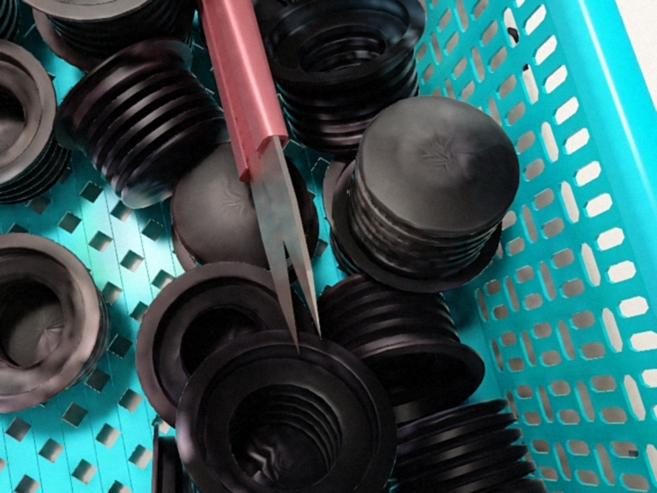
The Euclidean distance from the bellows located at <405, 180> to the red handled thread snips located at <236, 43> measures 4 centimeters.
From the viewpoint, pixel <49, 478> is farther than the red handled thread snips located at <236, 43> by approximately 2 centimeters.
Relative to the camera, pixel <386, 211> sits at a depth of 12 centimeters.
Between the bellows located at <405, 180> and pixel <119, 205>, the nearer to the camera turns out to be the bellows located at <405, 180>.
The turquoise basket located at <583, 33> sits 11 centimeters from the camera.
